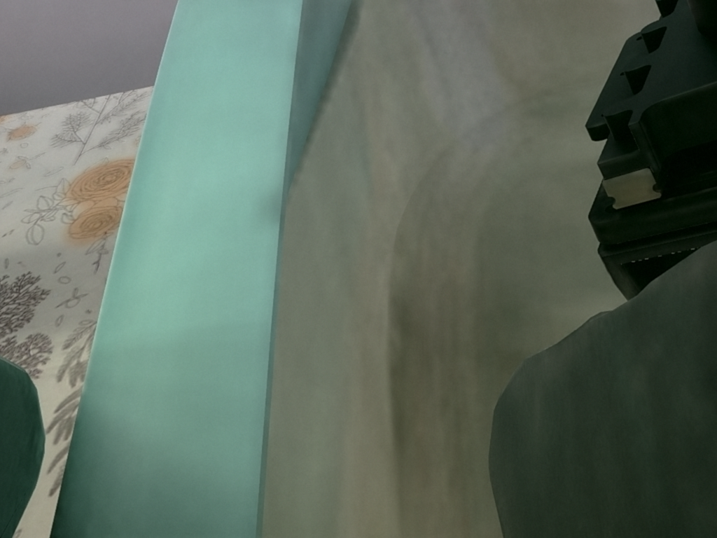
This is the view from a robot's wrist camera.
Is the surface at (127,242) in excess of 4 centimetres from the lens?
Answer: yes
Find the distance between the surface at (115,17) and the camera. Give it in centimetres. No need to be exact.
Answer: 55 centimetres
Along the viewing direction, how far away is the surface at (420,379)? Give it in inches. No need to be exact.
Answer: 9 inches
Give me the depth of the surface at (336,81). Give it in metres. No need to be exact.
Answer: 0.21 metres
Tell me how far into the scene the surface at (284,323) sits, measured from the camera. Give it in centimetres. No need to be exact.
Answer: 15 centimetres
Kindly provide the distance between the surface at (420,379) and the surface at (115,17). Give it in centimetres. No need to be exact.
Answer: 41 centimetres
